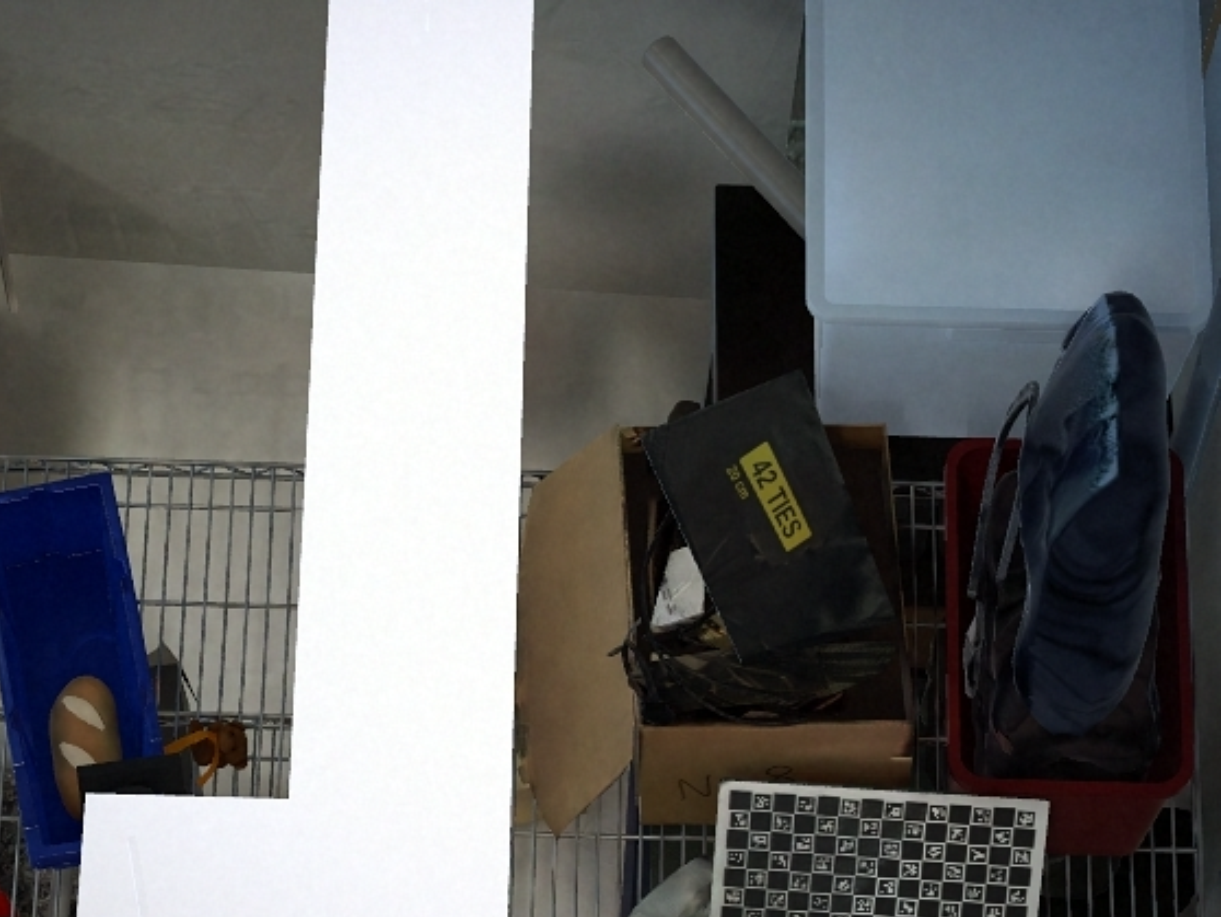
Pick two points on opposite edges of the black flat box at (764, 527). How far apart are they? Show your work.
Physical size ≈ 15.1 cm
Edge pixels: (693, 556), (848, 494)
Size in the image = √((848 − 693)² + (556 − 494)²) = 167 px
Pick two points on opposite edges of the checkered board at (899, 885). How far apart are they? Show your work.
Physical size ≈ 29.7 cm
Edge pixels: (713, 874), (1039, 894)
Size in the image = √((1039 − 713)² + (894 − 874)²) = 327 px
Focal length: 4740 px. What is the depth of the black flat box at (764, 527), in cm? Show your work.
Depth = focal length × physical size / size in the image = 4740 × 15.1 / 167 = 428.6 cm
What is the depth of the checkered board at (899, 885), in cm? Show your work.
Depth = focal length × physical size / size in the image = 4740 × 29.7 / 327 = 430.5 cm
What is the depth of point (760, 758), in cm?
432.1
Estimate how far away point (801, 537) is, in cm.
428.1
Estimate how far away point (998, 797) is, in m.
4.282
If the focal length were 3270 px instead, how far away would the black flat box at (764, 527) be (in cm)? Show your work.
Depth = focal length × physical size / size in the image = 3270 × 15.1 / 167 = 295.7 cm
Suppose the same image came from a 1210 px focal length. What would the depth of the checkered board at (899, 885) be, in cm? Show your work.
Depth = focal length × physical size / size in the image = 1210 × 29.7 / 327 = 109.9 cm
